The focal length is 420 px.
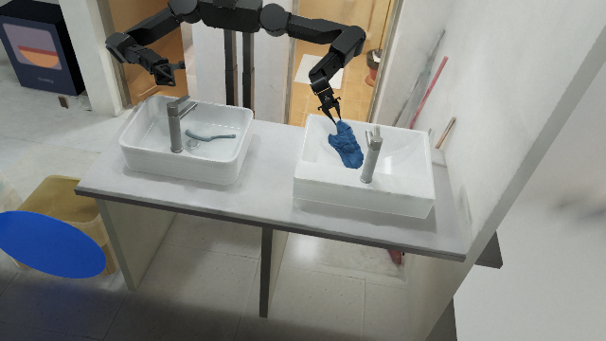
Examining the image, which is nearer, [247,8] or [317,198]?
[317,198]

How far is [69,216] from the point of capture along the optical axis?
7.262 ft

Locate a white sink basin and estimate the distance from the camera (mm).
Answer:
(151, 163), 1686 mm

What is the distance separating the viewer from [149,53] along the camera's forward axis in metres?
1.70

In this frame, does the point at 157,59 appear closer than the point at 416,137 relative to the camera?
Yes

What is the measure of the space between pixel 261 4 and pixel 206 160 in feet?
2.54

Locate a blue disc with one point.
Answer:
[34,236]

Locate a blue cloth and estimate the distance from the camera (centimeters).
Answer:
(344, 139), 169.2 centimeters

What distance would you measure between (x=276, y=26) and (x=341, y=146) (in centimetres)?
60.7

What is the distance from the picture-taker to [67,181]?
2388 millimetres

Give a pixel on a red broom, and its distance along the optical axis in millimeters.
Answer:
(413,121), 2237 millimeters

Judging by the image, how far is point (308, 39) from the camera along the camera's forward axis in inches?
73.57

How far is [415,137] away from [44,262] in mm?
1919

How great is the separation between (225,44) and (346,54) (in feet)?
2.21

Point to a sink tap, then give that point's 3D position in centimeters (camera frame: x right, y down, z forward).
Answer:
[370, 154], at (24.0, -5.5, 149.4)

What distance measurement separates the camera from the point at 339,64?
180.8 centimetres

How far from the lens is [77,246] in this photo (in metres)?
1.99

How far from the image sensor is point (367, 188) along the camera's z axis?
1569 millimetres

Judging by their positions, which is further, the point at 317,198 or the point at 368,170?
the point at 317,198

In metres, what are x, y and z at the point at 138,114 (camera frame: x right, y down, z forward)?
(-0.702, -0.241, 1.800)

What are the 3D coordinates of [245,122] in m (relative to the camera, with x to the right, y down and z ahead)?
(-0.261, -0.218, 1.921)

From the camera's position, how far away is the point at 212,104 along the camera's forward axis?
6.213 ft
